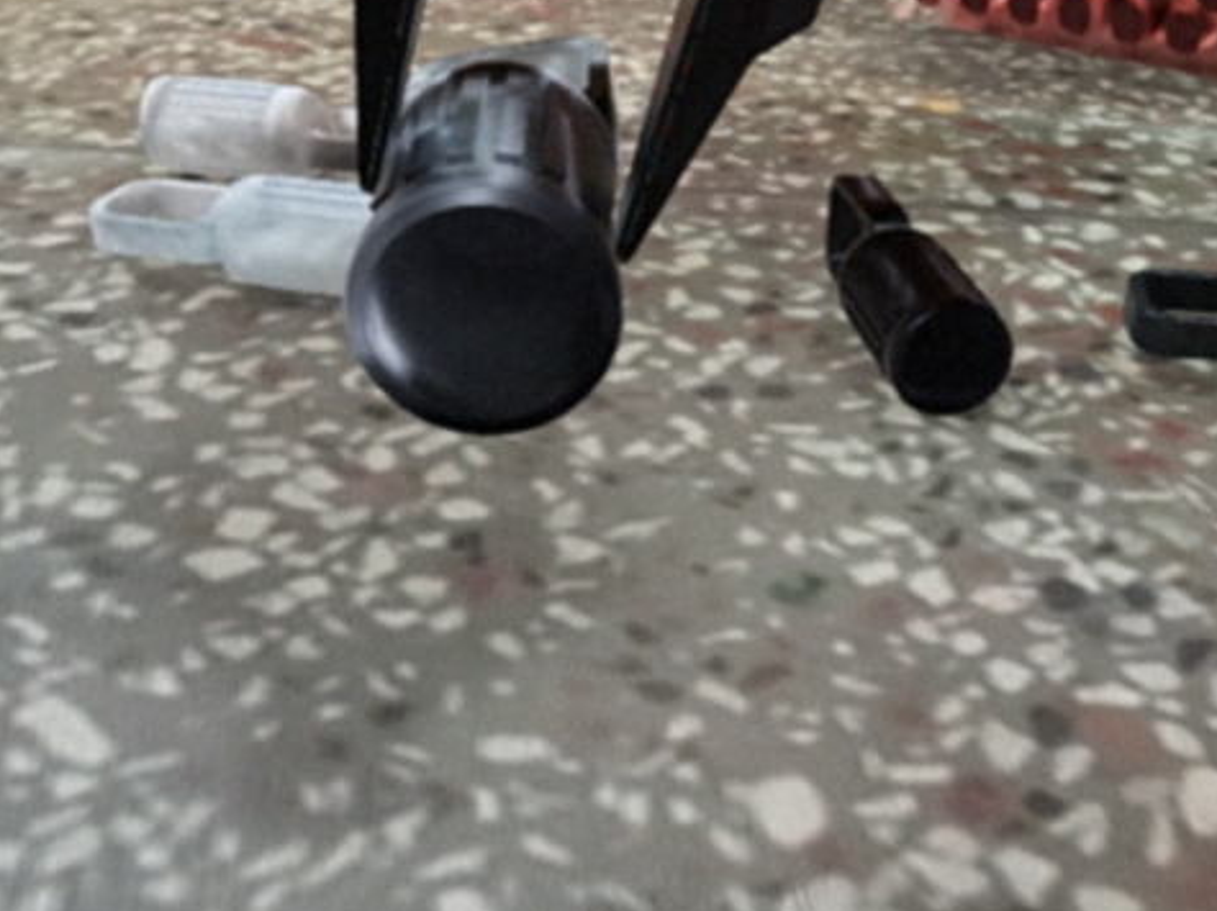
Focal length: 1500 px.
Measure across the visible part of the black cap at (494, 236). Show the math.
Real size ≈ 2.4 cm
Endpoints: (359, 239), (613, 234)
Size in the image = √((613 - 359)² + (239 - 234)²) = 254 px
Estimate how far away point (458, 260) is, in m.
0.18
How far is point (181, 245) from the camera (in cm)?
37.1
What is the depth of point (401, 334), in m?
0.16
